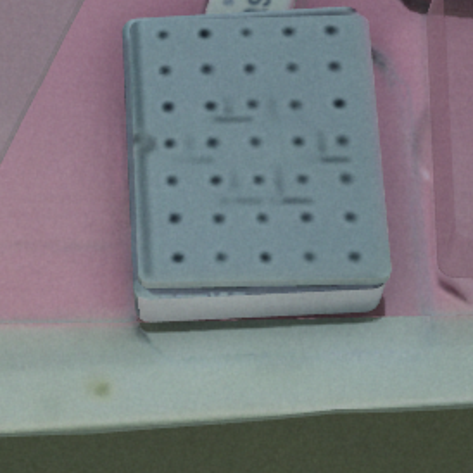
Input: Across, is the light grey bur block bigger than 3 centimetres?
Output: yes
